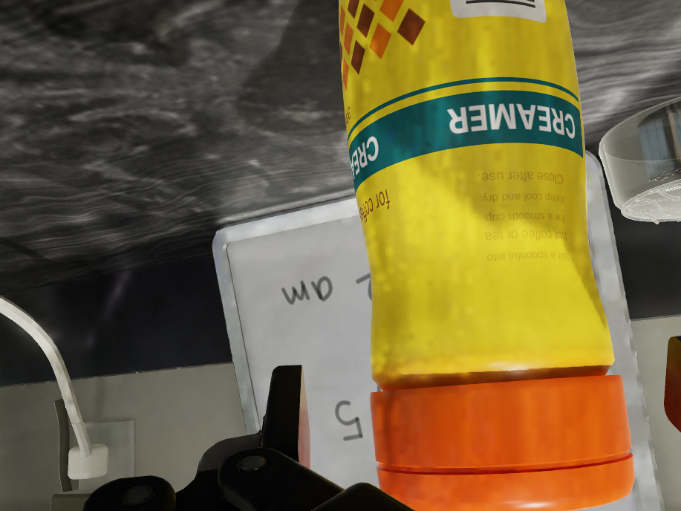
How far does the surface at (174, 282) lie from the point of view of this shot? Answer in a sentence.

It's about 620 mm away.

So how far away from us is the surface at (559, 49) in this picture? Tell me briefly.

Roughly 185 mm.

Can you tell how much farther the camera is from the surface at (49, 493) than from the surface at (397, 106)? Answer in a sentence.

That's about 491 mm.

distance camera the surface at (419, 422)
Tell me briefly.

Around 165 mm.

